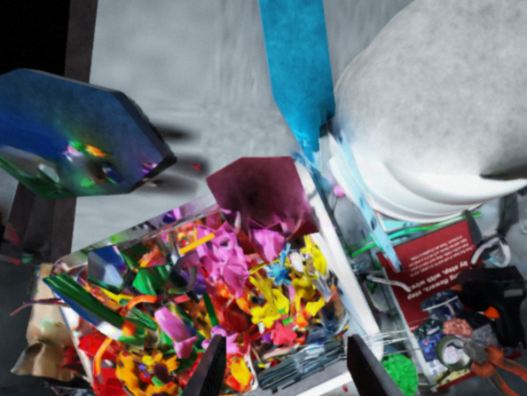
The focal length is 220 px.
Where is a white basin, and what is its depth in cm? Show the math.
Position in the image: (503, 83)
Opposite edges: (393, 17), (523, 187)
Apparent size = √((523 − 393)² + (187 − 17)²) = 214 px
Actual size ≈ 25.9 cm
Depth = focal length × actual size ÷ apparent size = 220 × 25.9 ÷ 214 = 26.6 cm
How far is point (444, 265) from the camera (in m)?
0.362
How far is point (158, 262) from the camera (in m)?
0.305
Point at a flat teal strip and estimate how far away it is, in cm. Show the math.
Position in the image: (295, 83)
Opposite edges: (268, 73), (330, 66)
Apparent size = √((330 − 268)² + (73 − 66)²) = 62 px
Actual size ≈ 10.1 cm
Depth = focal length × actual size ÷ apparent size = 220 × 10.1 ÷ 62 = 35.8 cm
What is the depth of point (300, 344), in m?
0.332
